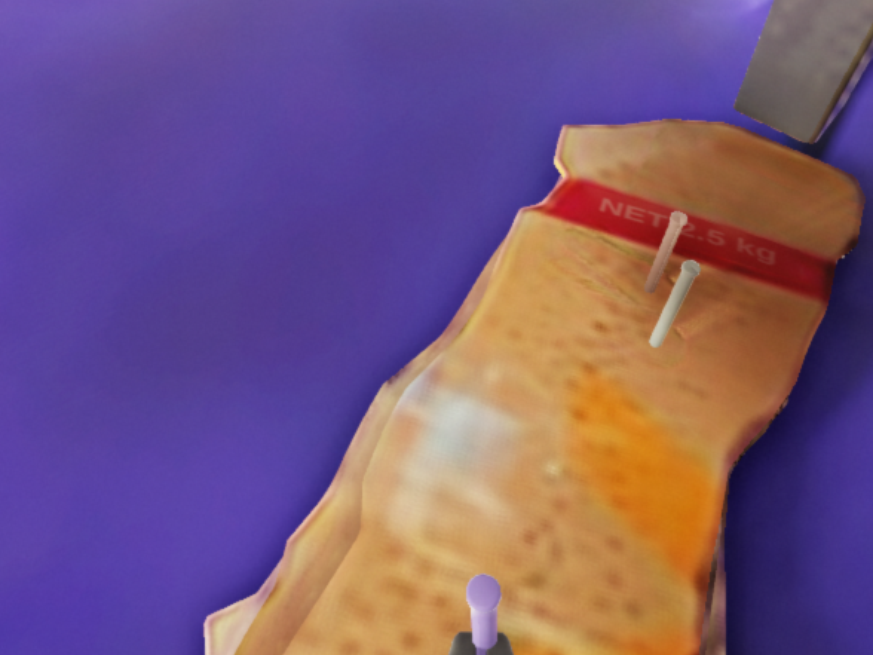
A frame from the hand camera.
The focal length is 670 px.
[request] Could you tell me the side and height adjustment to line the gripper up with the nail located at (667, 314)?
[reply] 55 mm right / 6 mm up
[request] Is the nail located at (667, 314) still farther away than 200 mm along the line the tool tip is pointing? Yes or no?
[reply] No
